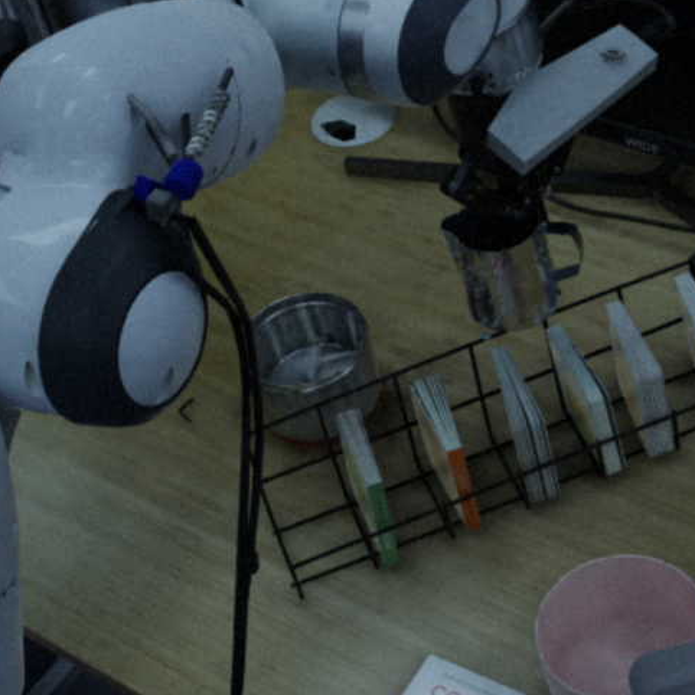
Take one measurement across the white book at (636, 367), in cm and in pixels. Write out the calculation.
Actual span: about 10.2 cm
Opposite edges: (611, 302), (656, 419)
Apparent span = sqrt((656 - 611)^2 + (419 - 302)^2) = 125 px
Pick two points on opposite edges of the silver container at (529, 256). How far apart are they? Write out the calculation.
Actual span: about 9.9 cm
Opposite edges: (461, 279), (582, 239)
Apparent span = sqrt((582 - 461)^2 + (279 - 239)^2) = 127 px
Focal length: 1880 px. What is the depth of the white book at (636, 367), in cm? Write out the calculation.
Distance from the camera = focal length * actual span / apparent span = 1880 * 10.2 / 125 = 153.4 cm
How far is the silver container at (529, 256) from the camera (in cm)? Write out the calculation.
Distance from the camera = focal length * actual span / apparent span = 1880 * 9.9 / 127 = 146.6 cm
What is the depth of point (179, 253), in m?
0.909
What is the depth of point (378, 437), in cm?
157.0
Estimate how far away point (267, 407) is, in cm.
162.6
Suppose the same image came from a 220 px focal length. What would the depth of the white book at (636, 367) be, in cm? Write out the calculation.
Distance from the camera = focal length * actual span / apparent span = 220 * 10.2 / 125 = 18.0 cm
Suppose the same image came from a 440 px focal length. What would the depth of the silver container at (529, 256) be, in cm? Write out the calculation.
Distance from the camera = focal length * actual span / apparent span = 440 * 9.9 / 127 = 34.3 cm
